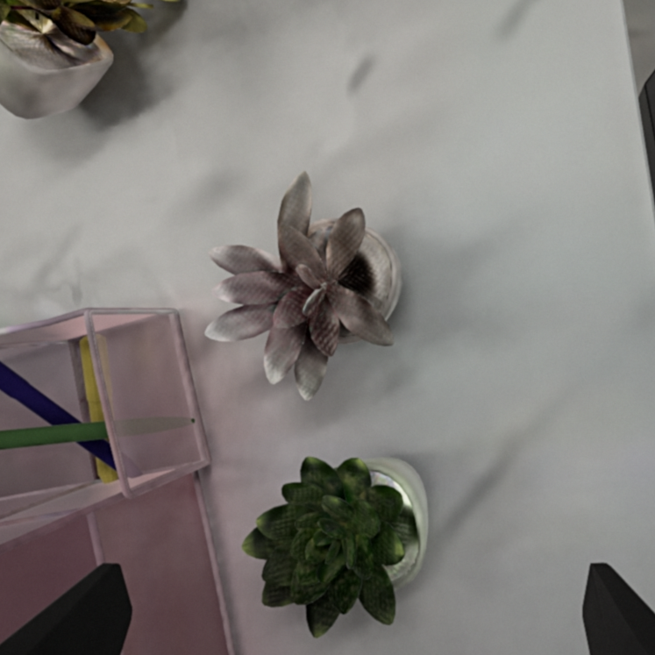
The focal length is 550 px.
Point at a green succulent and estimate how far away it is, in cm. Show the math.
Location: (310, 543)
Endpoints: (242, 547), (426, 547)
Size in pixels = 426 − 242 = 184 px
Real size ≈ 8.1 cm
Distance = focal length × real size / size in pixels = 550 × 8.1 / 184 = 24.2 cm
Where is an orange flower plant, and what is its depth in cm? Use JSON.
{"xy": [38, 36], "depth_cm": 31.7}
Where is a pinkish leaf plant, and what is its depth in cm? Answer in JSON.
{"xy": [352, 302], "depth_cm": 23.8}
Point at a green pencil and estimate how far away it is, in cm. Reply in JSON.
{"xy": [53, 436], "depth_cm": 27.4}
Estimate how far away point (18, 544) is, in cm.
21.1
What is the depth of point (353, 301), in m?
0.238
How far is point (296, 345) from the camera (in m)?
0.250
